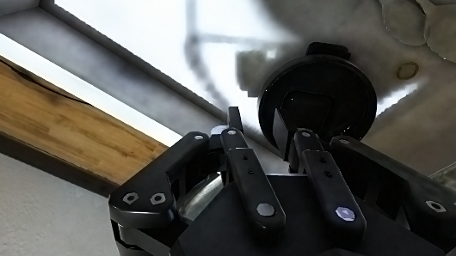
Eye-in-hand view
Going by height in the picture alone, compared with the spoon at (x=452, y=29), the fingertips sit lower.
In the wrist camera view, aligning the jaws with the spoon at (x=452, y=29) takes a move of 152 mm right and 63 mm up.
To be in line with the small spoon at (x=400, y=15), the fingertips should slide 109 mm right.
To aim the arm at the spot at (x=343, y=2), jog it 65 mm right and 82 mm up.
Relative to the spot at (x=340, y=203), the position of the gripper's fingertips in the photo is higher.
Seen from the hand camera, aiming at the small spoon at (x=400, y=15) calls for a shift up.
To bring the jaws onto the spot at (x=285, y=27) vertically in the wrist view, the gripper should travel 64 mm up.
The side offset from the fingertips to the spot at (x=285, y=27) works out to 25 mm right.
